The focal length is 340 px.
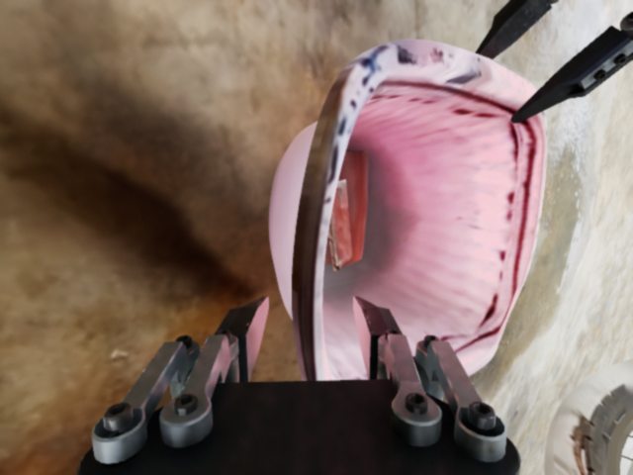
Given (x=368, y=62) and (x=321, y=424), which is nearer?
(x=321, y=424)

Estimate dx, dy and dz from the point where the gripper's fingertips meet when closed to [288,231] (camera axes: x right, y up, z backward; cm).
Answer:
(-1.4, 3.9, -1.1)

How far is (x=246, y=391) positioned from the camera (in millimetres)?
93

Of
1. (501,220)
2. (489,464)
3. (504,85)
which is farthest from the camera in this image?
(501,220)

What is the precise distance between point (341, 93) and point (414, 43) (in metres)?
0.051

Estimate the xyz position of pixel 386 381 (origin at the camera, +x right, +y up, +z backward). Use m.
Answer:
(0.020, -0.041, -0.096)

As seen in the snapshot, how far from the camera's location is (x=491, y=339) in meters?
0.271

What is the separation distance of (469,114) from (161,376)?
0.247m

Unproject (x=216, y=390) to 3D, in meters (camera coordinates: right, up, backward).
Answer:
(-0.028, -0.042, -0.093)

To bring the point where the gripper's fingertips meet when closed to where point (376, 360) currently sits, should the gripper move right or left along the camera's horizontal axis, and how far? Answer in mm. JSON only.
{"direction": "right", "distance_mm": 26}

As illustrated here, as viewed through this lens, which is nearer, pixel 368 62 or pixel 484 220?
pixel 368 62

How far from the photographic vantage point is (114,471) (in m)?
0.068

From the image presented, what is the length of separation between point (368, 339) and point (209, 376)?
0.066m

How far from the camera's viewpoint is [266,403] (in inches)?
3.45

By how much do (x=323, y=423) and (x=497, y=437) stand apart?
1.45 inches

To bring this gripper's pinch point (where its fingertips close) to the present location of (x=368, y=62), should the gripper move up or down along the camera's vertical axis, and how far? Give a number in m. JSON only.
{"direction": "up", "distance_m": 0.107}

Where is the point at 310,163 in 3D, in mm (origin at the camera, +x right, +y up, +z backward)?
(-3, 30, -140)

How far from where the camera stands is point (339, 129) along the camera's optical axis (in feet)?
0.447

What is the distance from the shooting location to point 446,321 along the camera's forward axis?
292 mm

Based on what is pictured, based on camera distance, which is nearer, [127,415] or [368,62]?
[127,415]

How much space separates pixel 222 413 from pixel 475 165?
0.856ft

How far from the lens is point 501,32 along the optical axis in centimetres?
22.4

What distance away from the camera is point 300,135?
0.215 metres

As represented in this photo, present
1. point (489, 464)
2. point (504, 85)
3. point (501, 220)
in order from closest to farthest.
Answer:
point (489, 464) → point (504, 85) → point (501, 220)

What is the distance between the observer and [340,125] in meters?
0.136

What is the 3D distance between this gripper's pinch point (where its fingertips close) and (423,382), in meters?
0.085
